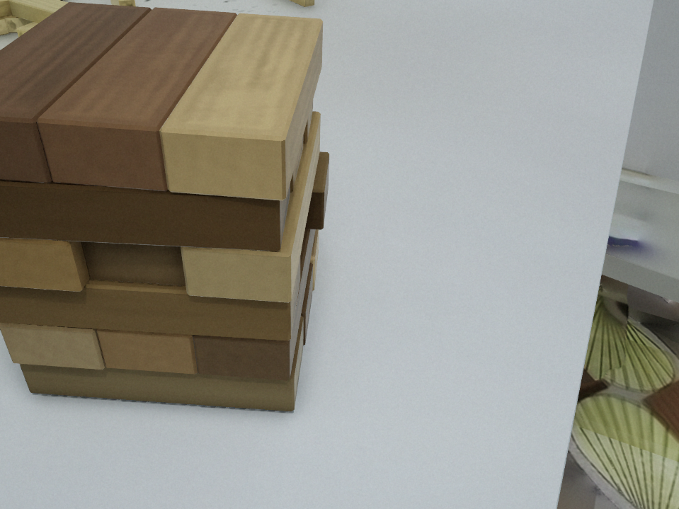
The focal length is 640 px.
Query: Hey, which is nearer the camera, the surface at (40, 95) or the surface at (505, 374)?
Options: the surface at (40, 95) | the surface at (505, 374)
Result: the surface at (40, 95)
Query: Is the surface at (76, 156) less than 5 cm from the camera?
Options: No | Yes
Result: No
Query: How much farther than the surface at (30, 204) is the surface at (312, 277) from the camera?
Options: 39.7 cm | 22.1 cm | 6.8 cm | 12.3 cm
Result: 6.8 cm
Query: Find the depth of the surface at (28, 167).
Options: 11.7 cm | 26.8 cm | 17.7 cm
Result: 11.7 cm
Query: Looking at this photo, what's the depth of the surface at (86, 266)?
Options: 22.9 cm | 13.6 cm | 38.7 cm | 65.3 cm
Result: 13.6 cm
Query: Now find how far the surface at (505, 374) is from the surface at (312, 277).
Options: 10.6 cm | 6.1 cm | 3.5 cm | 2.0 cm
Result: 6.1 cm
